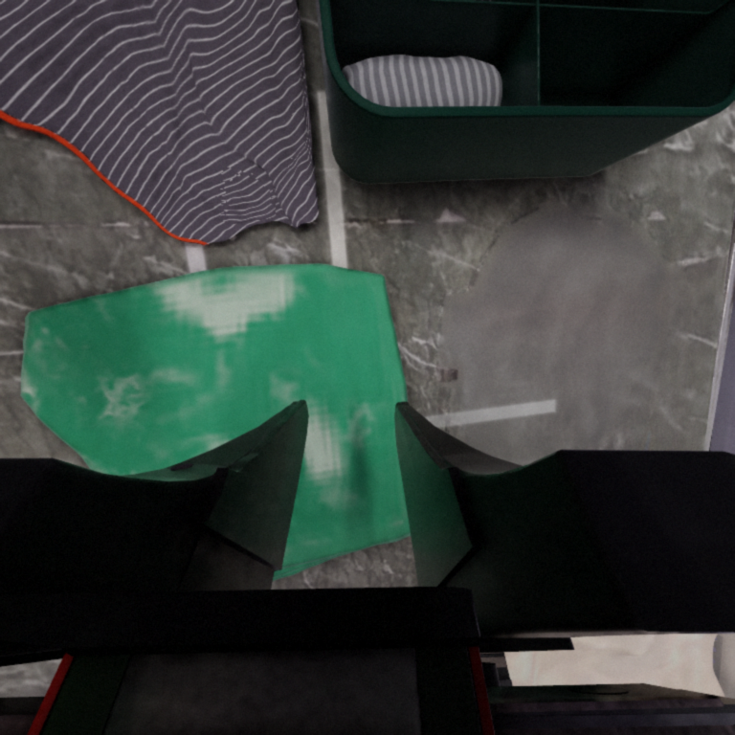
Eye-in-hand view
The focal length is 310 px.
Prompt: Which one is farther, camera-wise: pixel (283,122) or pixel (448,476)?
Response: It would be pixel (283,122).

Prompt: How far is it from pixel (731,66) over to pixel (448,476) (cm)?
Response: roughly 29.7 centimetres

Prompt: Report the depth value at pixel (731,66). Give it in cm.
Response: About 17.6 centimetres.

